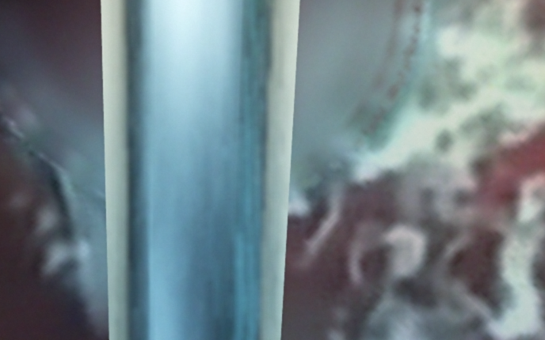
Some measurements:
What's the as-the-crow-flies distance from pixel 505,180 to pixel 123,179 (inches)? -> about 10.6in
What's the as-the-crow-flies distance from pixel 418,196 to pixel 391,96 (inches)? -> about 1.8in
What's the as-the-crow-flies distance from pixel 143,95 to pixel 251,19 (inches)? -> about 0.5in
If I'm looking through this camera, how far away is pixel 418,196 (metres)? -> about 0.308m
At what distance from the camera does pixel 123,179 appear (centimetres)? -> about 6.5cm
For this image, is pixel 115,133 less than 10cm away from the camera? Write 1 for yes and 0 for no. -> 1
